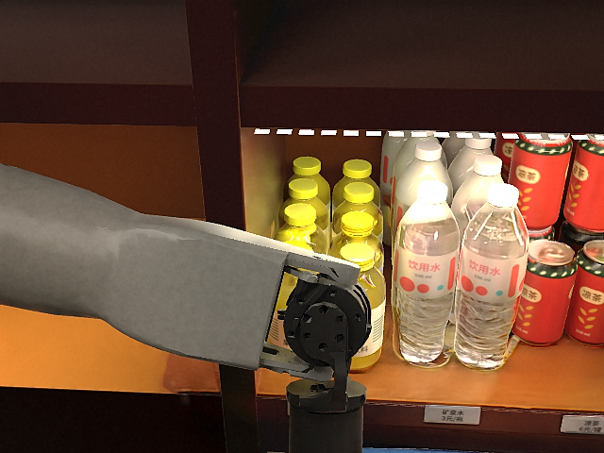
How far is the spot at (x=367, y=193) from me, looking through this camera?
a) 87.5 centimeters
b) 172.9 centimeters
a
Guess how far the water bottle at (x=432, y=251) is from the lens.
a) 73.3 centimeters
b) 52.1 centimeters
a
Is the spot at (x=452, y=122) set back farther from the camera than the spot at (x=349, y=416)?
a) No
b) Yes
b
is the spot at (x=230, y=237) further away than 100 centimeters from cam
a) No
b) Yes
a
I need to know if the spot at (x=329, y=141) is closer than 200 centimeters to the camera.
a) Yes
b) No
a
